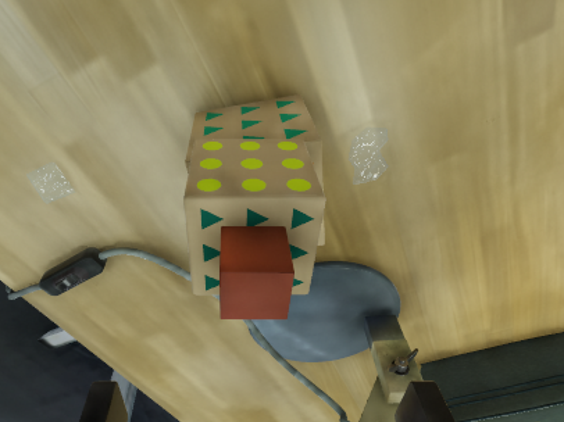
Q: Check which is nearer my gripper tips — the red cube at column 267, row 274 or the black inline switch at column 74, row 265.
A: The red cube.
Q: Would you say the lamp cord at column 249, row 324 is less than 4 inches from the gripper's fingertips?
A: No.
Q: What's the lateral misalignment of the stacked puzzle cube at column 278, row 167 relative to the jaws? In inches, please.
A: 0.4 inches to the right.
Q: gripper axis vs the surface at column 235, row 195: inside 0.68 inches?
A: No.
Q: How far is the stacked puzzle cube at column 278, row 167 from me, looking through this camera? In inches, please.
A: 6.1 inches.
